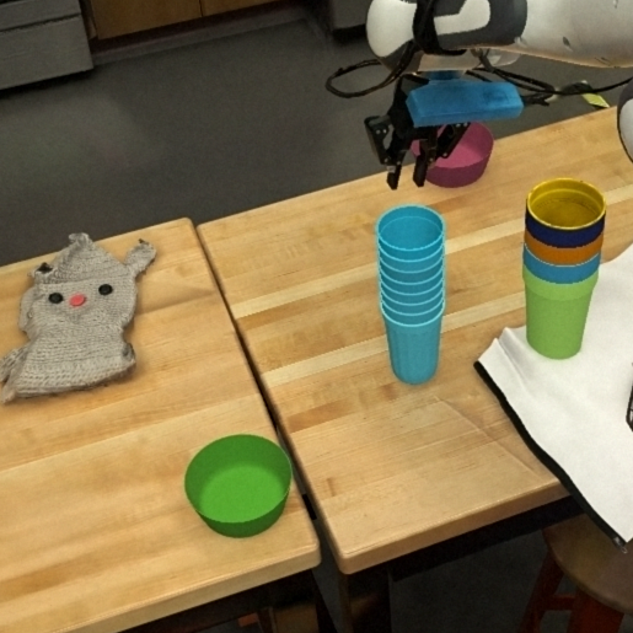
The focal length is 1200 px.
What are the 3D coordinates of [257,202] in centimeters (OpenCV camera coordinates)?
(-16.3, -31.6, 330.3)

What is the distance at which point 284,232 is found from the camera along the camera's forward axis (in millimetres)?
1675

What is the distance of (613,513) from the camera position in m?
1.315

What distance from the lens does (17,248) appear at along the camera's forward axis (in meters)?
3.223

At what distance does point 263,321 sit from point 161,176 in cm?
193.3

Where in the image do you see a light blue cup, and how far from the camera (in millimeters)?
(416, 240), 1365 millimeters

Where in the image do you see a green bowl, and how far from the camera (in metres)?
(242, 479), 1.374 metres

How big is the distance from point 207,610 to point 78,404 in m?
0.308

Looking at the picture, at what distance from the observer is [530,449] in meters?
1.374

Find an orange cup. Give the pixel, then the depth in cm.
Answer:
(554, 252), 132.0 cm

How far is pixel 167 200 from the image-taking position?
3329 millimetres

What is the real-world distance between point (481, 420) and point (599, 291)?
0.852 ft

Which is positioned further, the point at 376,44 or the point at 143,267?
the point at 143,267

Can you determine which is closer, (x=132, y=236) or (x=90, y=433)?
(x=90, y=433)

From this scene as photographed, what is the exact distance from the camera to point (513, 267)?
5.221ft

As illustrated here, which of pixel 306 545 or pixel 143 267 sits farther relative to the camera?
pixel 143 267

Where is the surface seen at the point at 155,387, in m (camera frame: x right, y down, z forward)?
(-0.200, 0.088, 1.490)

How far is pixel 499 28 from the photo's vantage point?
1086 millimetres

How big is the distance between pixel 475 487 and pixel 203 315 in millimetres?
442

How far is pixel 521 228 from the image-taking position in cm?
164.5
